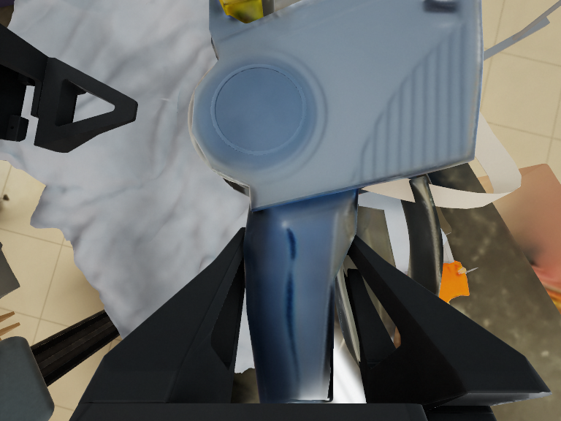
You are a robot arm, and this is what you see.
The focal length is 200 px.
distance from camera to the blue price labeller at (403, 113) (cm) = 9.0
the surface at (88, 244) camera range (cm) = 27.1
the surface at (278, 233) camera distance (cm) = 9.6
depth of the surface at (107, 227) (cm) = 27.1
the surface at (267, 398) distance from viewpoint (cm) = 9.0
